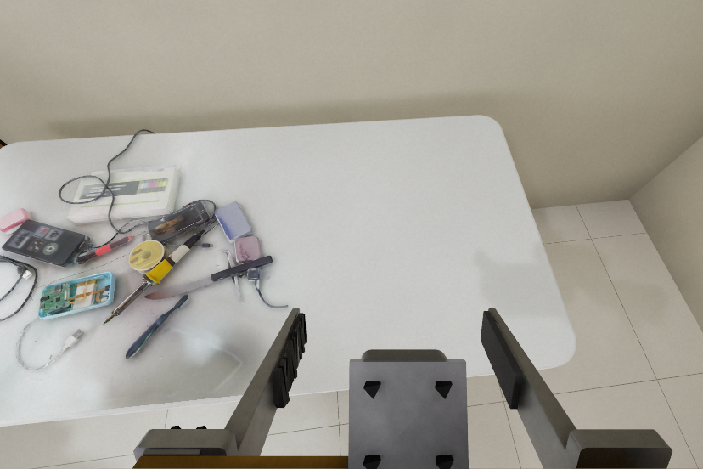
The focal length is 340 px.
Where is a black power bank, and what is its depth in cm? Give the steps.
Pixel: (42, 242)
Opposite edges: (40, 261), (51, 225)
Span in pixels = sqrt((51 - 40)**2 + (261 - 225)**2) = 38 px
Real span ~ 7.8 cm
Distance from the camera = focal length * real span / span in pixels = 340 * 7.8 / 38 = 69.8 cm
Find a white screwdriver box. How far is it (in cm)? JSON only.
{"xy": [150, 183], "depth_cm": 72.4}
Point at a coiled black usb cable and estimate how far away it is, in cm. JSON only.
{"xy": [21, 269], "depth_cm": 64.5}
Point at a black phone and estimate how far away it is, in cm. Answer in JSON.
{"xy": [190, 214], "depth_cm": 70.3}
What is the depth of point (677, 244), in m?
1.419
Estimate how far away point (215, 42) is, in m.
0.746
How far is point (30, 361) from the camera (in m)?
0.575
